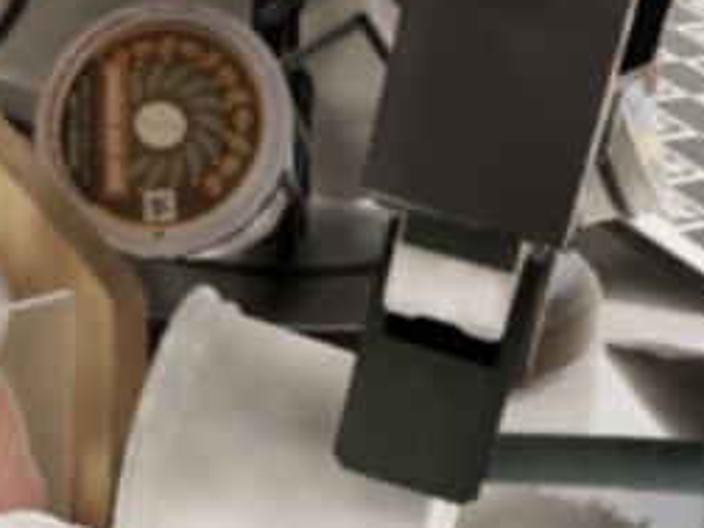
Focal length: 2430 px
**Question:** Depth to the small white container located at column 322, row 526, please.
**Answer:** 0.355 meters.

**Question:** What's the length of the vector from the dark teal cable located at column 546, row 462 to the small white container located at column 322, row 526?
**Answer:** Approximately 0.060 meters.

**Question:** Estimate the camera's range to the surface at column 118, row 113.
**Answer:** The depth is 0.465 meters.

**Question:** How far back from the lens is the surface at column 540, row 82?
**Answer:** I'd estimate 0.289 meters.

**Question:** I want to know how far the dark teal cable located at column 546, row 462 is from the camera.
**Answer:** I'd estimate 0.402 meters.

